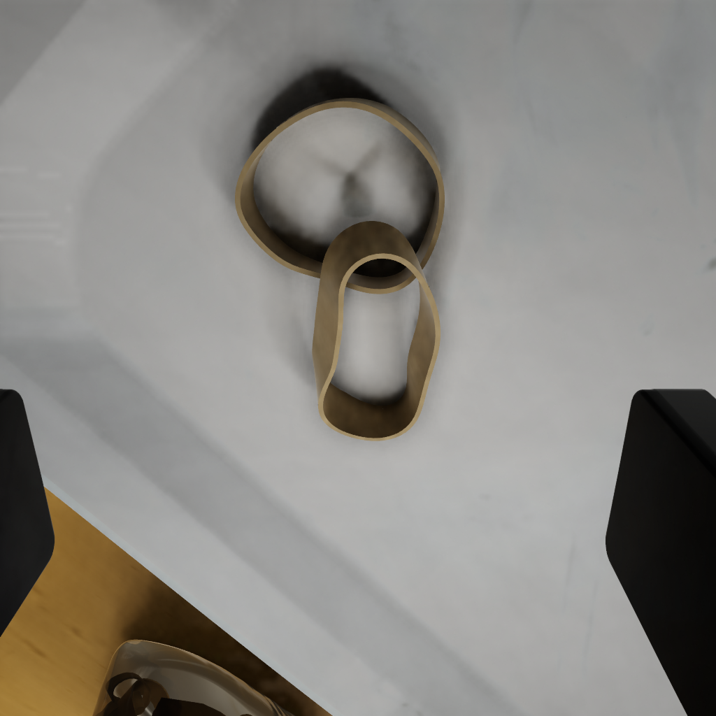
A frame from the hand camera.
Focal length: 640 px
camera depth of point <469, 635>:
18.9 cm
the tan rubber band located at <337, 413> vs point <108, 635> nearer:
the tan rubber band located at <337, 413>
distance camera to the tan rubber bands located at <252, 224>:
13.5 cm
